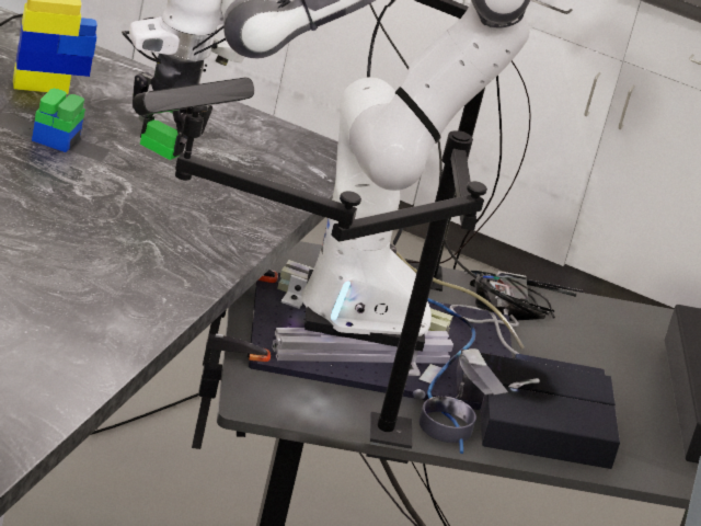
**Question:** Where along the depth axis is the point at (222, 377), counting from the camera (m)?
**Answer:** 4.14

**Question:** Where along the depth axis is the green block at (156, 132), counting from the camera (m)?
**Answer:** 4.07

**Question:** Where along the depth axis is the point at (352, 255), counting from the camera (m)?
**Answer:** 4.17

